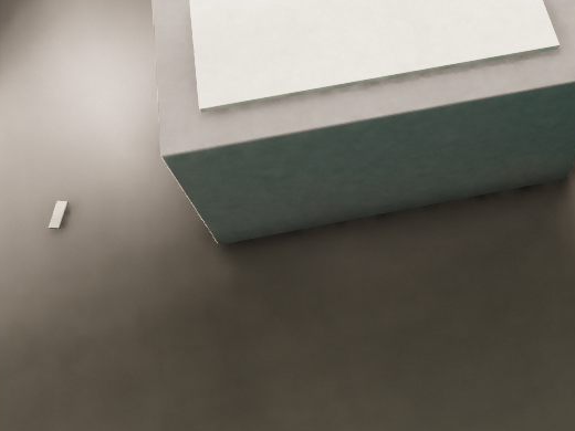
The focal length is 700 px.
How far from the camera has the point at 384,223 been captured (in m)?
0.311

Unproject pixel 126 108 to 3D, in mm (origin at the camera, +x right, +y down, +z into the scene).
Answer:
(-77, -52, 359)

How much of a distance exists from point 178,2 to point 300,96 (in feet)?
0.216

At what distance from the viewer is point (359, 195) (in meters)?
0.292

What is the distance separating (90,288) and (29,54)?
0.138m

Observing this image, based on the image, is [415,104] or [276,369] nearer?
[415,104]

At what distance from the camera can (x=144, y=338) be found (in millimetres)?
308

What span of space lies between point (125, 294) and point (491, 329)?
0.156 m

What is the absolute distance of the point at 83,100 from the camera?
365 mm

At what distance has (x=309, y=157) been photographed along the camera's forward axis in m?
0.260

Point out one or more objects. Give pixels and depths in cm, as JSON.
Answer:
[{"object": "grey box", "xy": [268, 185], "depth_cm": 27.5}]

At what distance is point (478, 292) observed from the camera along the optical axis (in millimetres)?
291

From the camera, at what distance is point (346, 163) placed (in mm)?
267

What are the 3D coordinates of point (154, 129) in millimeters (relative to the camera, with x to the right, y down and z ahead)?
(-63, -41, 351)

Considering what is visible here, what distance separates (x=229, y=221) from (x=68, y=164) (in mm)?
97

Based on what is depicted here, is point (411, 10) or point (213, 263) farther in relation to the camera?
point (213, 263)

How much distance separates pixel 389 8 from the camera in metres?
0.257

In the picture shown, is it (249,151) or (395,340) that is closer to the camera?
(249,151)
